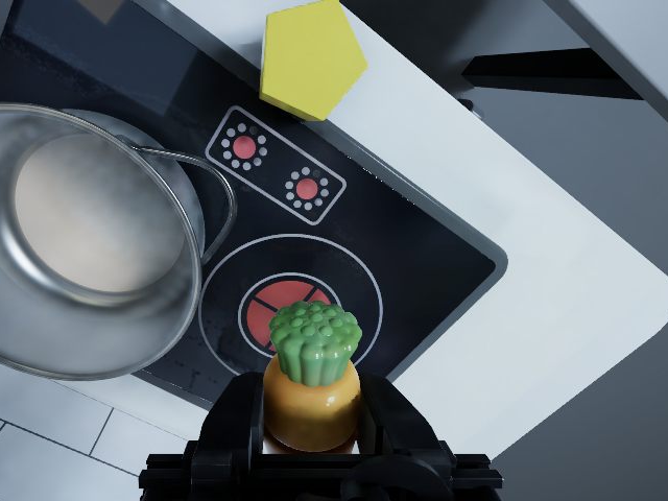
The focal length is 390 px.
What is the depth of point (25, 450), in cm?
21.4
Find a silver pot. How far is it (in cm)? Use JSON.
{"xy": [103, 217], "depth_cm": 20.3}
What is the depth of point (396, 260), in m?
0.214
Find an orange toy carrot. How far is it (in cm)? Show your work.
Pixel: (317, 421)
Opposite edges: (264, 375), (358, 378)
Span in pixels = √((358 − 264)² + (378 − 375)²) = 94 px
Actual span ≈ 3.3 cm
Distance from the camera = focal length × actual span ÷ span in pixels = 390 × 3.3 ÷ 94 = 13.7 cm
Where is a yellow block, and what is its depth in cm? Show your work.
Pixel: (307, 72)
Opposite edges: (261, 56), (367, 63)
Span in pixels = √((367 − 261)² + (63 − 56)²) = 106 px
Actual span ≈ 3.8 cm
Distance from the camera = focal length × actual span ÷ span in pixels = 390 × 3.8 ÷ 106 = 14.0 cm
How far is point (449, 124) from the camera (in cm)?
18.9
